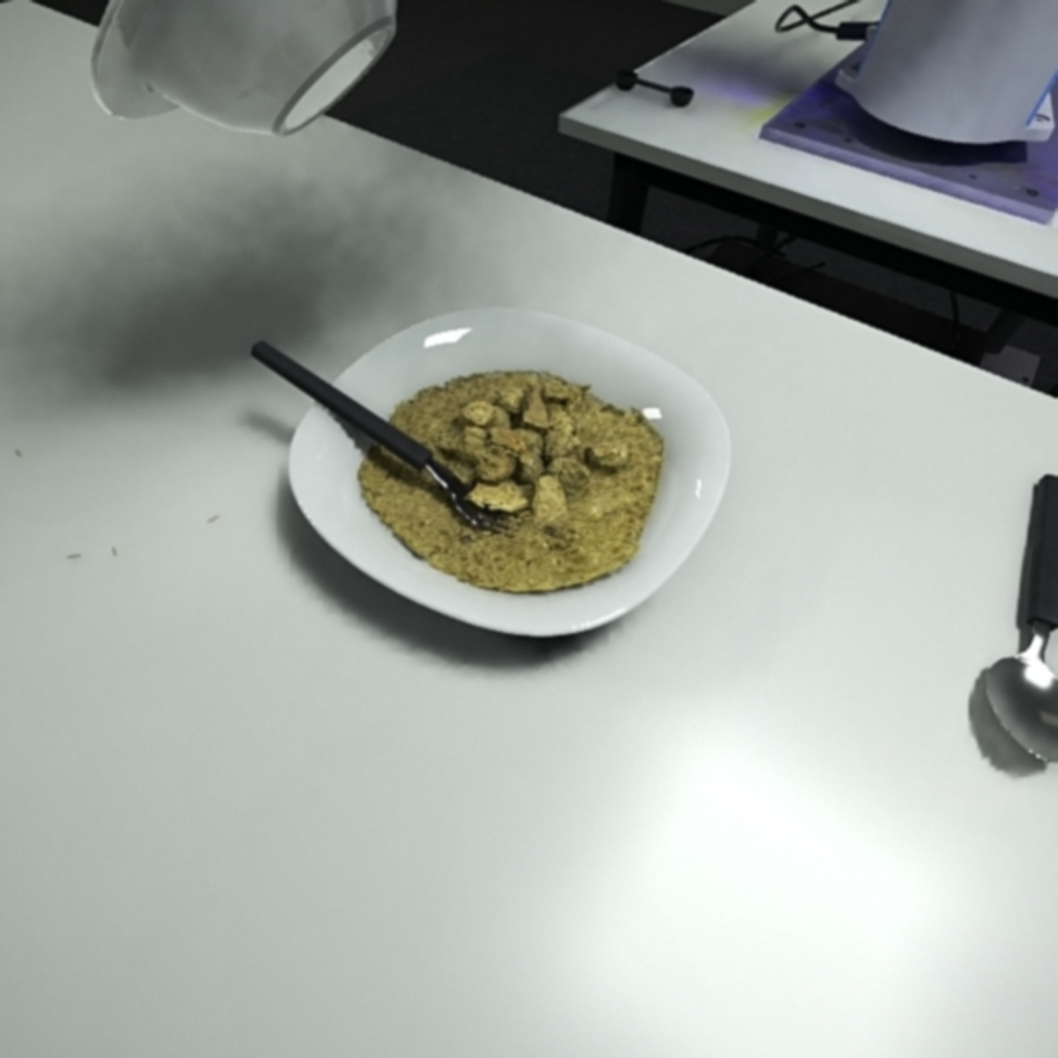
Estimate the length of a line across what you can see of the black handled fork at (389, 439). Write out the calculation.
Real size ≈ 17.1 cm
Edges: (259, 341), (515, 535)
Size in the image = √((515 − 259)² + (535 − 341)²) = 321 px
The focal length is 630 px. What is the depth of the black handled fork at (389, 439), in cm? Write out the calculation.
Depth = focal length × real size ÷ size in the image = 630 × 17.1 ÷ 321 = 33.6 cm
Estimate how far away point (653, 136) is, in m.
0.593
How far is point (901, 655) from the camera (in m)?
0.305
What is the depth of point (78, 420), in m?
0.379
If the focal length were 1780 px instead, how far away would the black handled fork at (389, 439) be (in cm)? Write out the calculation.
Depth = focal length × real size ÷ size in the image = 1780 × 17.1 ÷ 321 = 94.8 cm
